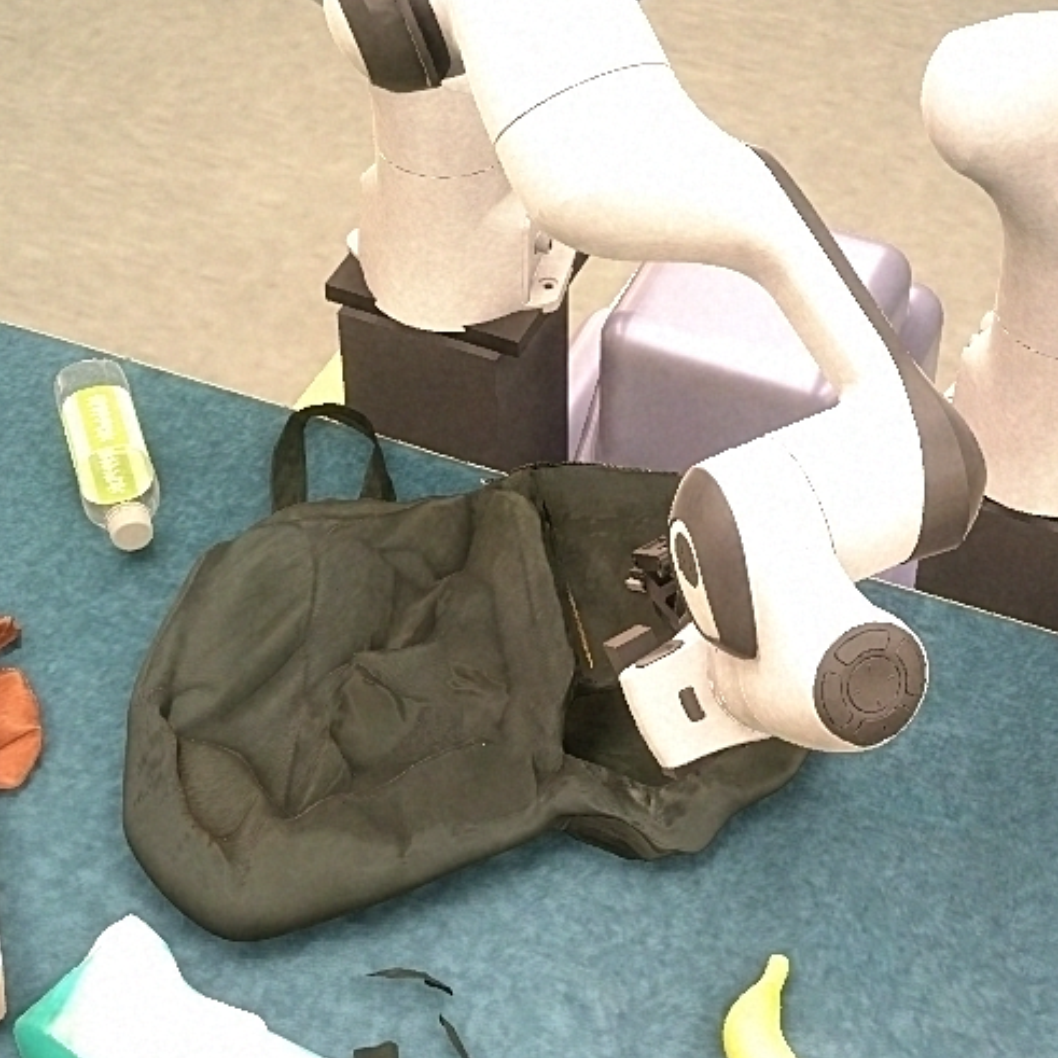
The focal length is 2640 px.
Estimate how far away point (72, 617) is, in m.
1.878
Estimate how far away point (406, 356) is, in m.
2.121
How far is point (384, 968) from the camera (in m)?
1.682
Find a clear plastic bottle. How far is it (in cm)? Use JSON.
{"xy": [119, 460], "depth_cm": 190.9}
